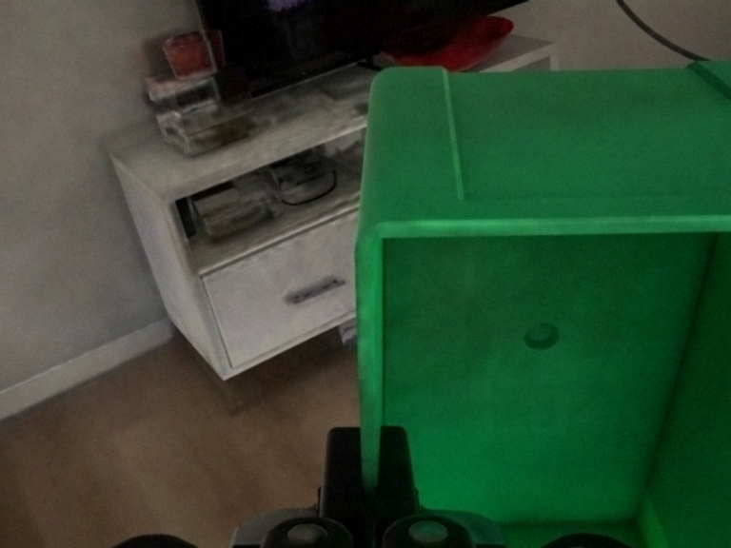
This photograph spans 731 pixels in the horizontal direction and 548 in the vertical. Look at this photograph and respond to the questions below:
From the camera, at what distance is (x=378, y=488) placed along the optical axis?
129mm

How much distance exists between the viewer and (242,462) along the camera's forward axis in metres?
1.92

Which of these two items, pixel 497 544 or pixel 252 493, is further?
pixel 252 493

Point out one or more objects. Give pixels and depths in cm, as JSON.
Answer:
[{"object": "rectangular box", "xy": [221, 107], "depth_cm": 195.5}, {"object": "red bowl", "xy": [472, 51], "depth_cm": 203.6}, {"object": "small box", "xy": [159, 85], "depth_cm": 195.5}, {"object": "red container", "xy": [179, 49], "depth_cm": 188.9}]

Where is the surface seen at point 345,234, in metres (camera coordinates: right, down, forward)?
(-0.049, -0.095, 2.079)

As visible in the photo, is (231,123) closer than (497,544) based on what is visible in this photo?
No

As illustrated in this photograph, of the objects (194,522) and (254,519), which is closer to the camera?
(254,519)

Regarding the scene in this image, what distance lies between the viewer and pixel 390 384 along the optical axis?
19.5cm

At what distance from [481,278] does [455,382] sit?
0.03 metres

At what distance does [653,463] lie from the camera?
8.35 inches

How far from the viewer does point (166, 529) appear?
178.0 centimetres

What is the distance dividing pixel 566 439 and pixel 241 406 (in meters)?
1.94

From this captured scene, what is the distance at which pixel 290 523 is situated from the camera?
0.11 m

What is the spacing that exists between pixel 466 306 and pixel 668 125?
0.06 metres

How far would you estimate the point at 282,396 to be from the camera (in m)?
2.10

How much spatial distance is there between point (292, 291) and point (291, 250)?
0.342 feet

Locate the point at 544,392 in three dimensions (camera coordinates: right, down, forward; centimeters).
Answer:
(4.1, 2.7, 19.7)

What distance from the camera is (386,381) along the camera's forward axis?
7.65 inches
